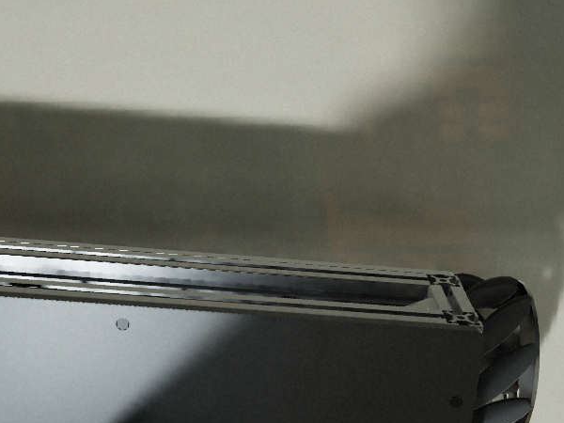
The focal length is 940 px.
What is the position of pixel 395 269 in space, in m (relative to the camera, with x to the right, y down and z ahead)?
(0.100, 0.051, 0.824)

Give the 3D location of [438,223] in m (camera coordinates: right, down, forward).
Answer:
(0.162, 0.012, 0.966)

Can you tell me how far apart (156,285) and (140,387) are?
4.16 inches

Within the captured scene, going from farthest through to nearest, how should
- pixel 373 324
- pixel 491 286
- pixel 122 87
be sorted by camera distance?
1. pixel 122 87
2. pixel 491 286
3. pixel 373 324

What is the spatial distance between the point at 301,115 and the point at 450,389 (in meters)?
0.336

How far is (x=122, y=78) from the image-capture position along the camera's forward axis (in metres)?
0.922

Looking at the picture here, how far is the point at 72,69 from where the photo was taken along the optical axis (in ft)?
3.017

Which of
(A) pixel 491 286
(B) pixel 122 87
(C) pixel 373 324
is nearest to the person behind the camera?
(C) pixel 373 324

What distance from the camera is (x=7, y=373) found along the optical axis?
0.712 m

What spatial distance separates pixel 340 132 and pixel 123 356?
34.6cm

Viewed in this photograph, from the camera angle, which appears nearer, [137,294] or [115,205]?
[137,294]

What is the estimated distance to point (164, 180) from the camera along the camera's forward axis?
952 millimetres

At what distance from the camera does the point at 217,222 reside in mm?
964

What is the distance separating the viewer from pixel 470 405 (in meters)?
0.722

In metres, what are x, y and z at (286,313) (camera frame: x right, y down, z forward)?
(0.003, 0.077, 0.707)

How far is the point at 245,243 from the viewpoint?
0.971m

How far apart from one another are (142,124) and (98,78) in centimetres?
6.1

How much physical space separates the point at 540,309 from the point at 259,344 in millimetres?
411

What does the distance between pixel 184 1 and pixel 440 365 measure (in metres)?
0.427

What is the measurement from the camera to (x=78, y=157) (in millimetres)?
944

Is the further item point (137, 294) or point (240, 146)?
point (240, 146)

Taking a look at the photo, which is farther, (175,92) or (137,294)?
(175,92)

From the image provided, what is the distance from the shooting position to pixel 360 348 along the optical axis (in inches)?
27.85
